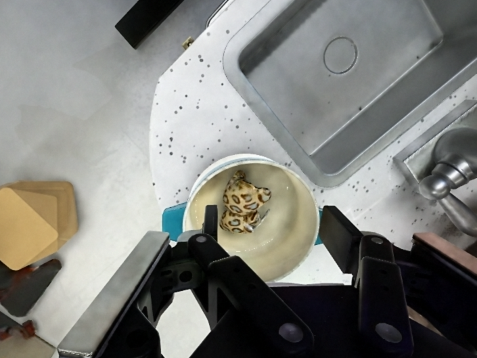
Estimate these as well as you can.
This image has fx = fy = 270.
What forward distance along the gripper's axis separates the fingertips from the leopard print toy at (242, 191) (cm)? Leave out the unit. 8.5
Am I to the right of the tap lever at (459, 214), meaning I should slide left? No
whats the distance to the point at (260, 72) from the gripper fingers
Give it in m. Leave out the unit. 0.223
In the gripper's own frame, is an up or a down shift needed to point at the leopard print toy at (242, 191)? down
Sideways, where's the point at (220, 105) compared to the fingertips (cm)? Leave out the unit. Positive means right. -2.8
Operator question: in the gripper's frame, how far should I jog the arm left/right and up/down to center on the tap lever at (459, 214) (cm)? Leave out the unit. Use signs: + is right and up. (19.8, -3.9)
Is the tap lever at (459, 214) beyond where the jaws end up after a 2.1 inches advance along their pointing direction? Yes
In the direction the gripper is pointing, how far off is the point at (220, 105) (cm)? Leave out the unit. 13.1
